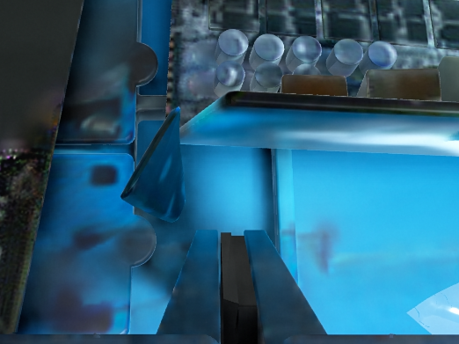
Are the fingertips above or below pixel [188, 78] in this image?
below
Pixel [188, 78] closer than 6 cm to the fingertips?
yes
